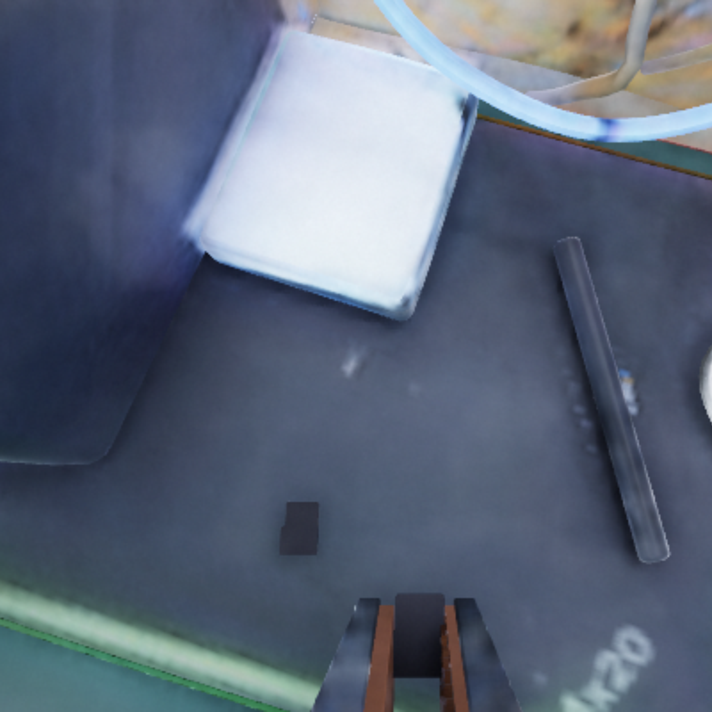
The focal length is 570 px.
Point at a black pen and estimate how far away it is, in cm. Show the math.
Position in the image: (632, 483)
Edge pixels: (566, 238), (656, 562)
Size in pixels = √((656 - 566)² + (562 - 238)²) = 336 px
Physical size ≈ 9.8 cm
Distance from the camera = focal length × physical size / size in pixels = 570 × 9.8 / 336 = 16.6 cm
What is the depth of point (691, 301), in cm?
18.3
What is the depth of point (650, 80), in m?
0.192
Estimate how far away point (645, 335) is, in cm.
18.1
